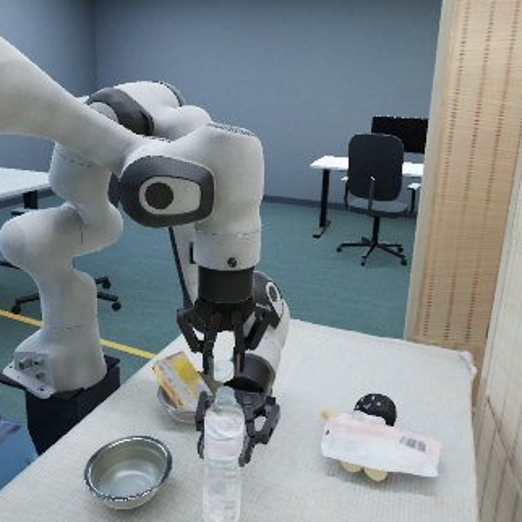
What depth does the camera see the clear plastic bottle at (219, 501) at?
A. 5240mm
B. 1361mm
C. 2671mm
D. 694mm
D
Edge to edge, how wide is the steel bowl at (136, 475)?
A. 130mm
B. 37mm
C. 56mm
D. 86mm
A
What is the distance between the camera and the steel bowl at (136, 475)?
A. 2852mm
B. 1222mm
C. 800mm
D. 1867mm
C
